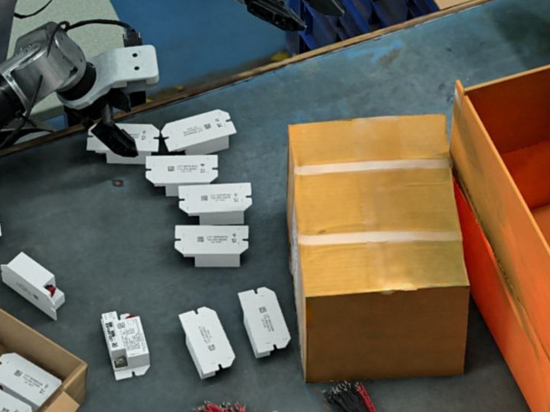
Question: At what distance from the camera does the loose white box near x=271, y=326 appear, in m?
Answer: 2.82 m.

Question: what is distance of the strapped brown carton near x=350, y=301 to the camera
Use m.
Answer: 2.69 m.

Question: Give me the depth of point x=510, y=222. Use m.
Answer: 2.66 m.

